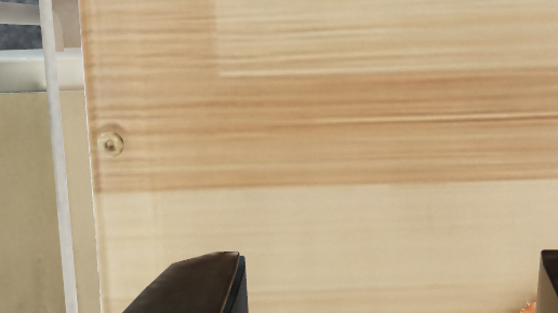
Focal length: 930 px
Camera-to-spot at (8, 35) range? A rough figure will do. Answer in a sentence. The distance between the lens and the spot at (8, 35) is 79cm.
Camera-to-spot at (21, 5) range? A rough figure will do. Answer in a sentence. The distance between the lens and the spot at (21, 5) is 45cm.
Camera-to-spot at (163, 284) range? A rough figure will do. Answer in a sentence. The distance between the lens and the spot at (163, 284) is 15cm.
